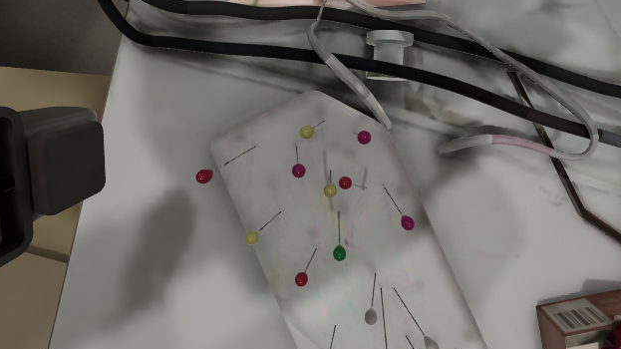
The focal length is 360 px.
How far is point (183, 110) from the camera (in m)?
0.183
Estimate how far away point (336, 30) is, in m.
0.180
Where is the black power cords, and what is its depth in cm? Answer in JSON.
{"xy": [159, 2], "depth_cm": 15.9}
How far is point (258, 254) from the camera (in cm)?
17.2
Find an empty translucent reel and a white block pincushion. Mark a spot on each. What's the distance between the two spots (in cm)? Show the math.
Empty translucent reel: pixel (383, 50), depth ~ 16.6 cm
White block pincushion: pixel (410, 327), depth ~ 17.8 cm
Difference across the image ~ 13.6 cm
Depth difference = 17.8 - 16.6 = 1.2 cm
Straight-line distance = sqrt(difference across the image**2 + depth difference**2) = sqrt(13.6**2 + 1.2**2) = 13.7 cm
